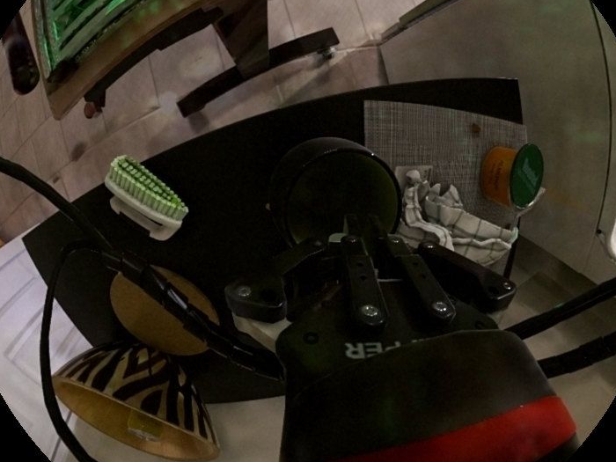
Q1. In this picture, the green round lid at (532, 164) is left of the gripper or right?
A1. Right

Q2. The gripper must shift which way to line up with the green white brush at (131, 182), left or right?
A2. Left

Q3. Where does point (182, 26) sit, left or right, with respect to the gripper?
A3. Left

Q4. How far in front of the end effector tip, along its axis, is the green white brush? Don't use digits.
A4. Thirty-four millimetres

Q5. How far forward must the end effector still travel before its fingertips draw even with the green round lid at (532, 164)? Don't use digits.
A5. Ninety millimetres

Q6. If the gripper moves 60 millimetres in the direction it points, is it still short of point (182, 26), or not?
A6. Yes

